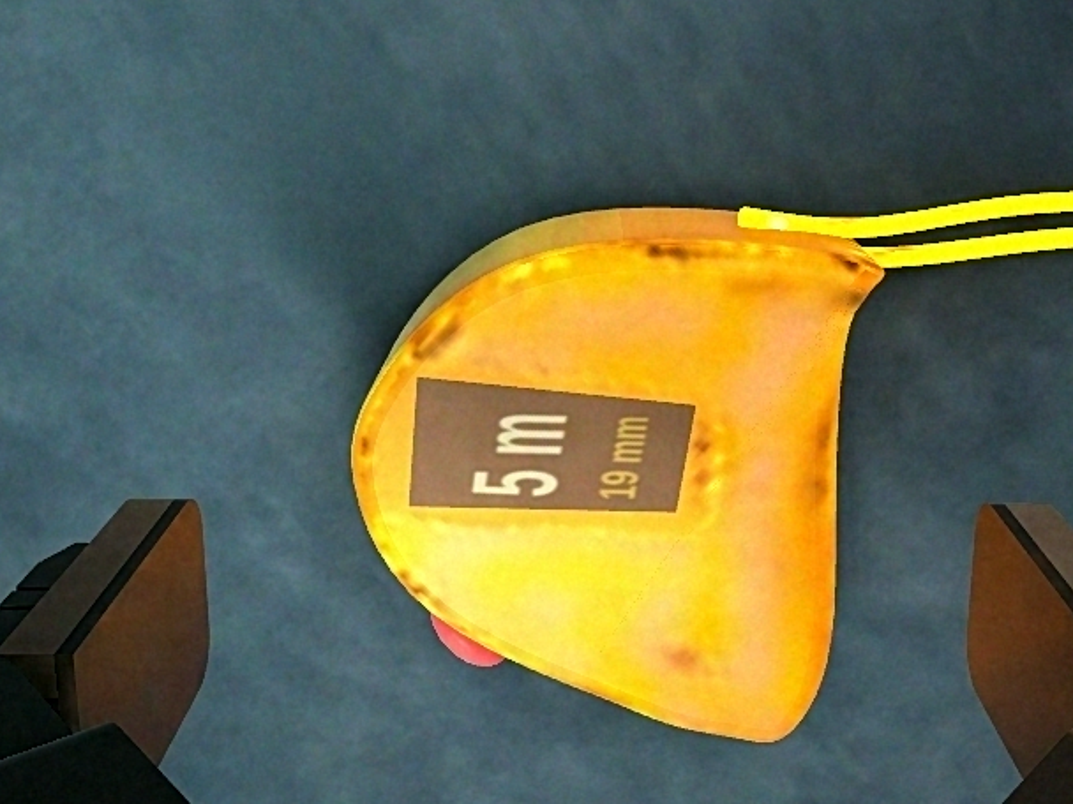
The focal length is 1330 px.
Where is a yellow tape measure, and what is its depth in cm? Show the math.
Position in the image: (630, 519)
Edges: (795, 215), (813, 697)
Span in the image = √((813 - 795)² + (697 - 215)²) = 482 px
Real span ≈ 6.9 cm
Depth = focal length · real span / span in the image = 1330 · 6.9 / 482 = 19.0 cm
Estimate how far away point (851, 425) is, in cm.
21.2
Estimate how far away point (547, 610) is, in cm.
18.6
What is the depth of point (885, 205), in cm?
20.4
